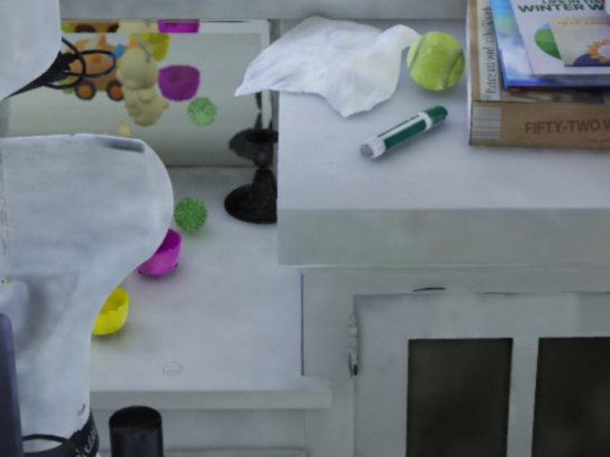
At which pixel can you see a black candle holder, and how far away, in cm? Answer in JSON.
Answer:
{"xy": [261, 208], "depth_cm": 207.0}

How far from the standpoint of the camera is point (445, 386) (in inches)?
71.42

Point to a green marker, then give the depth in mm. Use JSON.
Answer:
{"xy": [395, 138], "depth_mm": 1759}

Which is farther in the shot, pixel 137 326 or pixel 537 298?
pixel 137 326

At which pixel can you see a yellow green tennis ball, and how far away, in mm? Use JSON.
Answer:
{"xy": [445, 66], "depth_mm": 1847}

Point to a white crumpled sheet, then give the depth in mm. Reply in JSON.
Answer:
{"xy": [306, 52], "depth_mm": 1917}

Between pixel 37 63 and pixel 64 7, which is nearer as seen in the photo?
pixel 37 63

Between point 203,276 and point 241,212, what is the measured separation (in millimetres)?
137

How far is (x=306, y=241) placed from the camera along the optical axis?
1682mm

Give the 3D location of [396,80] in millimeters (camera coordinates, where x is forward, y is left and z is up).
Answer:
(1889, -98, 160)

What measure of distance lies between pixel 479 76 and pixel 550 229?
0.204 meters

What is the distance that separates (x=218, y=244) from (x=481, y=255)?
0.427 meters

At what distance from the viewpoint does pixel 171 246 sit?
1.989 meters

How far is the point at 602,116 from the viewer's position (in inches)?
68.67

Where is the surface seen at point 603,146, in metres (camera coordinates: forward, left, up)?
(1.761, -0.300, 0.083)

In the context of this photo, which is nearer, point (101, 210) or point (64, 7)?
point (101, 210)

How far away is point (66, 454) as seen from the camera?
1.419 m

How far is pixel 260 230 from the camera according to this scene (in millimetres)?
2051

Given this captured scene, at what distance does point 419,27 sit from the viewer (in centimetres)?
203.1

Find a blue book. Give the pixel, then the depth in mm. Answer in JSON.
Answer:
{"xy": [513, 77], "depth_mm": 1778}

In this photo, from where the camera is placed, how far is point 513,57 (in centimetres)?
181.9

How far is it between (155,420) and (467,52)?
2.889 ft
